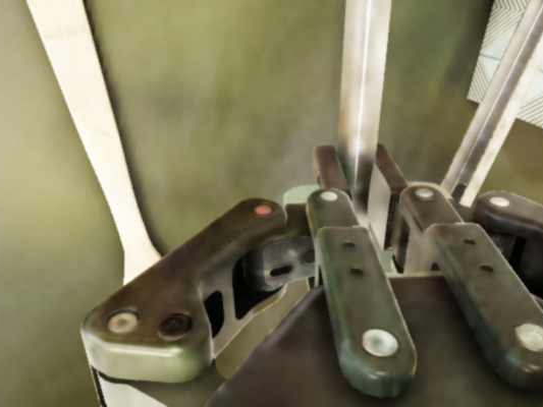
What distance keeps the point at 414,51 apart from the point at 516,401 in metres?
0.24

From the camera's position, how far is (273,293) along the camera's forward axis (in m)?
0.13

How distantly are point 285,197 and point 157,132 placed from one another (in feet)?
0.41

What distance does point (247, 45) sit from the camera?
0.24 metres

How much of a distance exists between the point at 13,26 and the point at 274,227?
161 mm

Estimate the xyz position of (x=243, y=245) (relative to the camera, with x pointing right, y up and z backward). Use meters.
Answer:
(-0.006, -0.010, -0.112)

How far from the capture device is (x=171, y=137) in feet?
0.81

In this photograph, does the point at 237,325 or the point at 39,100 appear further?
the point at 39,100

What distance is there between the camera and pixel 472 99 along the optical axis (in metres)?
0.30

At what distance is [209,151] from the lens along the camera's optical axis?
0.844ft

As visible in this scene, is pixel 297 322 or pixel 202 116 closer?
pixel 297 322

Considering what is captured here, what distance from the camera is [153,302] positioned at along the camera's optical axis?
9.1 cm

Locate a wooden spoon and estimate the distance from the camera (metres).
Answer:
(107, 152), 0.232 metres

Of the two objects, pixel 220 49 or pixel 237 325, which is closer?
pixel 237 325

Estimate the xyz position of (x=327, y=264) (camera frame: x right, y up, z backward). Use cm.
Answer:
(1.1, -1.2, -9.4)

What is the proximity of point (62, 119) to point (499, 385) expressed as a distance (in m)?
0.21

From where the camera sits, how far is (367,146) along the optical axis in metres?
0.15

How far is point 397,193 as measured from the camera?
0.444 ft
